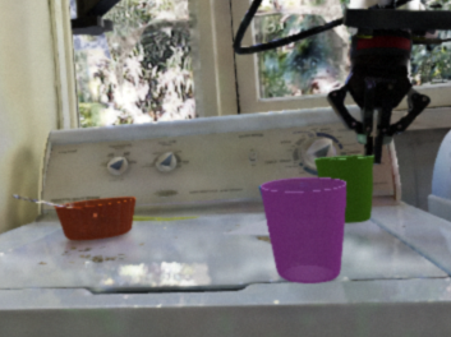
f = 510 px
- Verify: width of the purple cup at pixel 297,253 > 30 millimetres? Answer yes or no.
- Yes.
